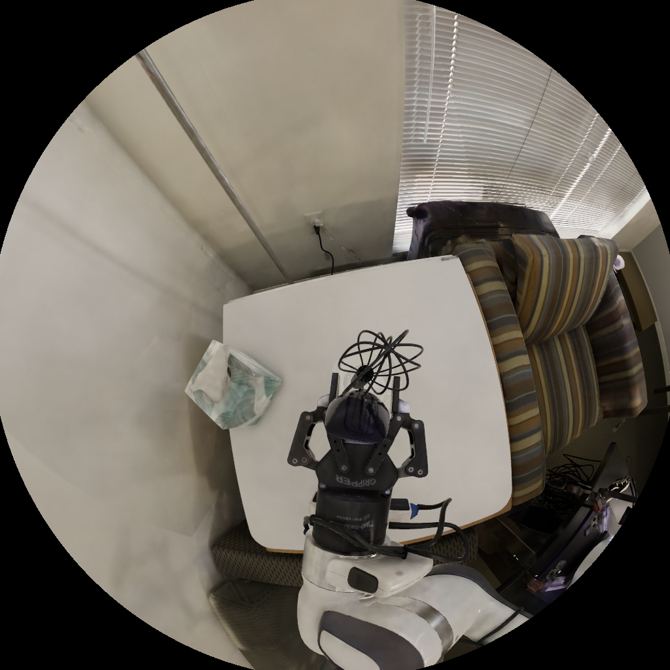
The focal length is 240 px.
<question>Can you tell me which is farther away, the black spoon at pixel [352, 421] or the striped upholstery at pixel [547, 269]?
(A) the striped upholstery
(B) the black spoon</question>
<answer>(A)</answer>
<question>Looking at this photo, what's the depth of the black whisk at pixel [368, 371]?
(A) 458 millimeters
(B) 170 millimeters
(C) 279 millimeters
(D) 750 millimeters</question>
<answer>(C)</answer>
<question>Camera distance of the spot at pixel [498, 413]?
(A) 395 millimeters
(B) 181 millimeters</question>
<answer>(A)</answer>
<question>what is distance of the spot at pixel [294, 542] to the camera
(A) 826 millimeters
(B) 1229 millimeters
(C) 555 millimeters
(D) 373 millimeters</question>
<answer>(D)</answer>
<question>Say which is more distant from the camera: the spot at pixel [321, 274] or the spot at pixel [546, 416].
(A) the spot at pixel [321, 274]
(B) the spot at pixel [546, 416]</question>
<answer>(A)</answer>
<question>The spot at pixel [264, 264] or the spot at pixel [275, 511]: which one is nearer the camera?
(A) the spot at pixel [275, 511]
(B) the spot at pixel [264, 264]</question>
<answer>(A)</answer>
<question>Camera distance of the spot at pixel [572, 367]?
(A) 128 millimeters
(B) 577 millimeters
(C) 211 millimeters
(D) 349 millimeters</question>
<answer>(B)</answer>
